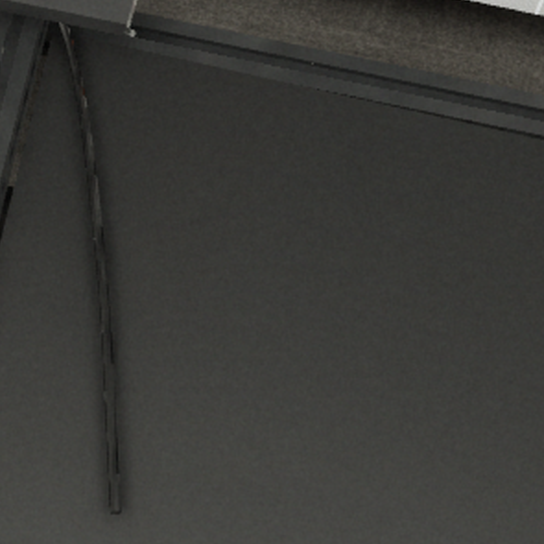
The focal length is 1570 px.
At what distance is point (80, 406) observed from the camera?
36.17 inches

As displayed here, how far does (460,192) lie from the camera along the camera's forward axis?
991 mm

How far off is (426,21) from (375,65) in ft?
3.063

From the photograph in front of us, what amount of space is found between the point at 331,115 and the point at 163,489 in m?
0.268

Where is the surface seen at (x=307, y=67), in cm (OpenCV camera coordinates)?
(2.3, -13.5, 103.3)

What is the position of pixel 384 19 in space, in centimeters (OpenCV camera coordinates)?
(13.9, -31.2, 193.6)

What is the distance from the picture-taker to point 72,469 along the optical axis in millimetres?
904

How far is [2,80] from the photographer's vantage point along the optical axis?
98.1 cm

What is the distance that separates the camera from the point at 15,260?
953mm

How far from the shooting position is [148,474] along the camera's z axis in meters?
0.905

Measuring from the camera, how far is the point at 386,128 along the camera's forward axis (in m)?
1.006

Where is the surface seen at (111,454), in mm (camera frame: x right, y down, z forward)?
(-92, 105, 901)

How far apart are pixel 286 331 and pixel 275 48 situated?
0.201 meters

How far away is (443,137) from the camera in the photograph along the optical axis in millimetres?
1006

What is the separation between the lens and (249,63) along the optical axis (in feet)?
3.364

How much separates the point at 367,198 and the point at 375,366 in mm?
111
